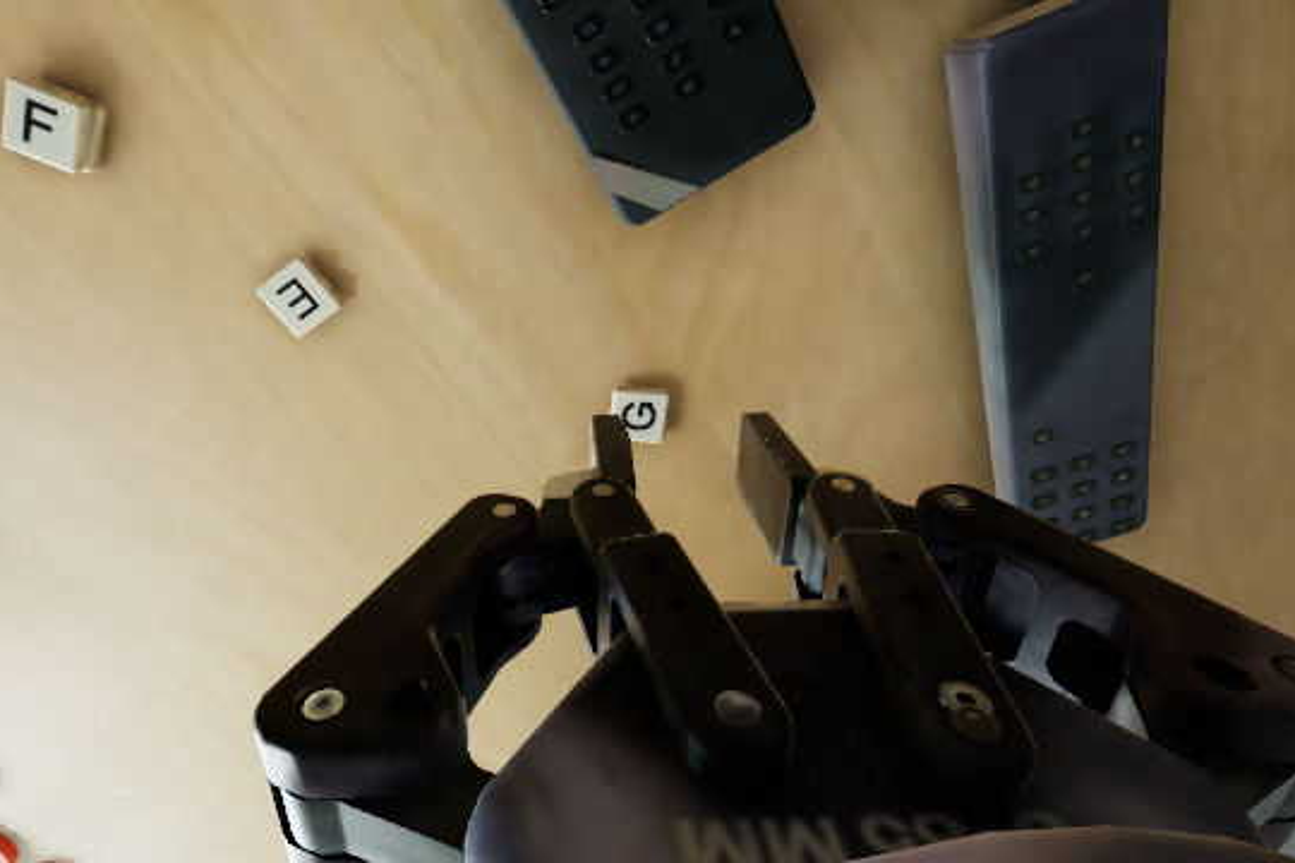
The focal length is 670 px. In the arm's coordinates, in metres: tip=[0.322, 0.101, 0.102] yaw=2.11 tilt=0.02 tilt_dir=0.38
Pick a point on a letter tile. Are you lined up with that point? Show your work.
Letter tile: at (58, 137)
Where the gripper would land: (647, 370)
Error right in the image ~ -0.162 m
Error up in the image ~ 0.072 m
Image right, in the arm's axes = (cos(yaw), sin(yaw)) = (cos(2.11), sin(2.11)) = (-0.513, 0.858)
Image up, in the arm's axes = (-sin(yaw), cos(yaw)) = (-0.858, -0.513)
Move = error right * image right + error up * image up = -0.162 * (-0.513, 0.858) + 0.072 * (-0.858, -0.513) = (0.021, -0.176) m
Goal = tip + move = (0.322, 0.101) + (0.021, -0.176) = (0.343, -0.075) m
Length of the move = sqrt(0.021**2 + (-0.176)**2) = 0.177 m
Lined up (within 0.02 m)? 0.177 >= 0.02, so no
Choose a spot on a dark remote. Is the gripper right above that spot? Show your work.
Dark remote: at (1053, 320)
Where the gripper would land: (647, 370)
Error right in the image ~ 0.114 m
Error up in the image ~ 0.023 m
Image right, in the arm's axes = (cos(yaw), sin(yaw)) = (cos(2.11), sin(2.11)) = (-0.513, 0.858)
Image up, in the arm's axes = (-sin(yaw), cos(yaw)) = (-0.858, -0.513)
Move = error right * image right + error up * image up = 0.114 * (-0.513, 0.858) + 0.023 * (-0.858, -0.513) = (-0.078, 0.086) m
Goal = tip + move = (0.322, 0.101) + (-0.078, 0.086) = (0.244, 0.187) m
Length of the move = sqrt((-0.078)**2 + 0.086**2) = 0.116 m
Lined up (within 0.02 m)? 0.116 >= 0.02, so no
